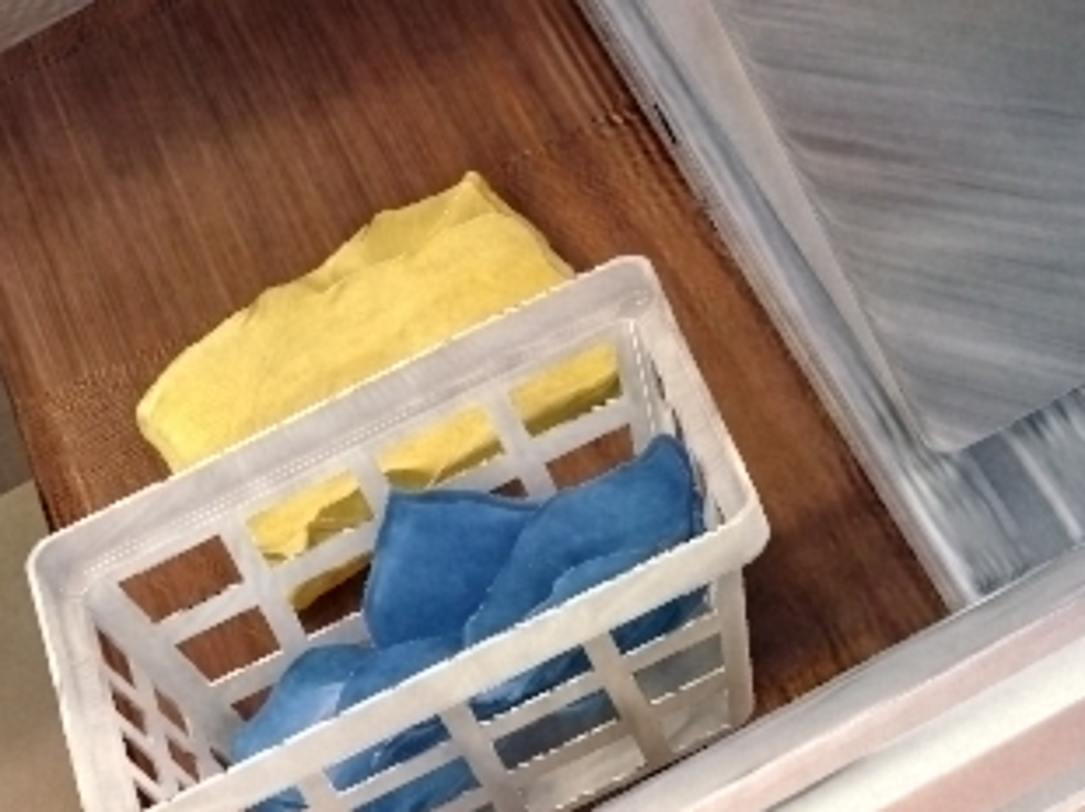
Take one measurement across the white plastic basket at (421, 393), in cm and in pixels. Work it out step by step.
Real span ≈ 14.9 cm
Opposite edges: (77, 783), (741, 462)
Apparent span = √((741 - 77)² + (783 - 462)²) = 738 px
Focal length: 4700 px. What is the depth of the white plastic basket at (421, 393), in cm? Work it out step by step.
Distance = focal length × real span / apparent span = 4700 × 14.9 / 738 = 94.9 cm
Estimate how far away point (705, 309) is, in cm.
106.8
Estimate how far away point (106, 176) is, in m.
1.218
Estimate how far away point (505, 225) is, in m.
1.106
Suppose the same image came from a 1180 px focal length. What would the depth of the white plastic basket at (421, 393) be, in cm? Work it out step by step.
Distance = focal length × real span / apparent span = 1180 × 14.9 / 738 = 23.8 cm
